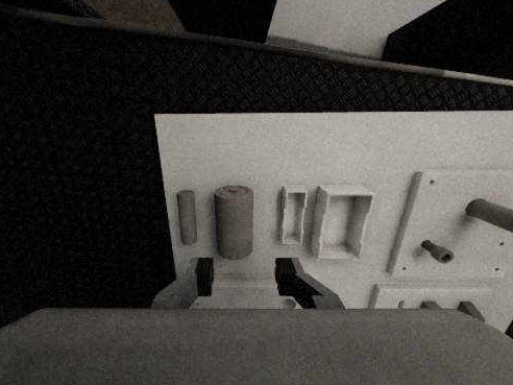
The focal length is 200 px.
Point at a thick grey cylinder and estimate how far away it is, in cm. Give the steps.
Position in the image: (230, 242)
Endpoints: (233, 185), (233, 259)
Apparent size = 259 - 185 = 74 px
Actual size ≈ 6.3 cm
Distance from the camera = focal length · actual size / apparent size = 200 · 6.3 / 74 = 17.0 cm
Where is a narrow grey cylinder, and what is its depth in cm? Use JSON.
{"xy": [185, 201], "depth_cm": 17.0}
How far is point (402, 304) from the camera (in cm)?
21.1
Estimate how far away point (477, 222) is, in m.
0.178
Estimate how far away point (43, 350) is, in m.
0.069
